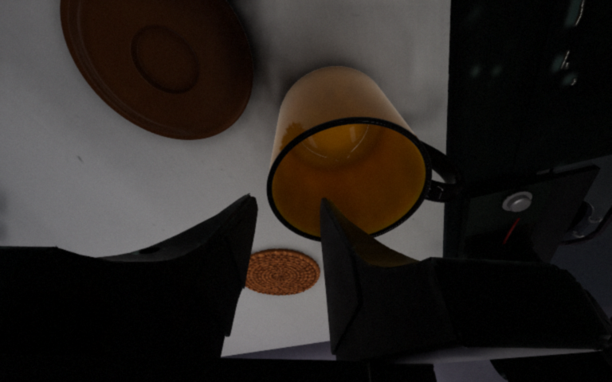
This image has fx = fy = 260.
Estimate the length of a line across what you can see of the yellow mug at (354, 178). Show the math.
True size ≈ 10.6 cm
Opposite edges: (281, 105), (400, 225)
Size in pixels = √((400 - 281)² + (225 - 105)²) = 169 px
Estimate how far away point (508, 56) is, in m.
0.180
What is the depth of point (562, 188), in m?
0.252
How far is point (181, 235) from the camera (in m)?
0.085
